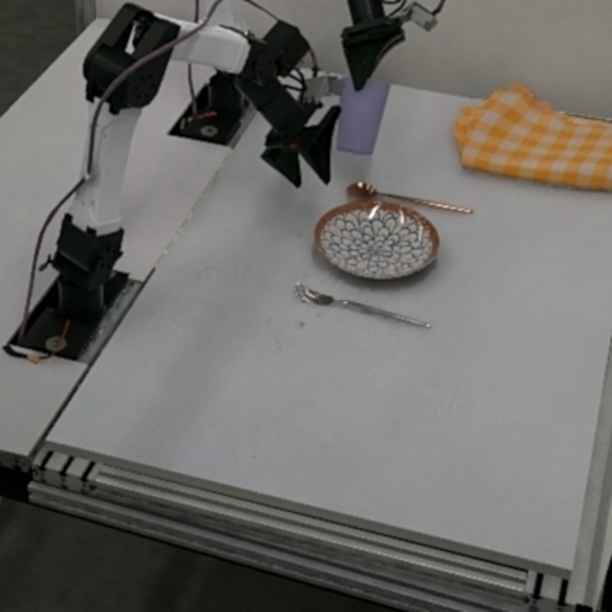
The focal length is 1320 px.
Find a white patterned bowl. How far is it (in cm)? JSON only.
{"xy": [358, 241], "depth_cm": 211.1}
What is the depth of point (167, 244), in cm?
209.4
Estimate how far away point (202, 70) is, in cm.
256.3
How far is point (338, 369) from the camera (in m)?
1.870
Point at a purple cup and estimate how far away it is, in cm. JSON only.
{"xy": [360, 112], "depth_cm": 218.2}
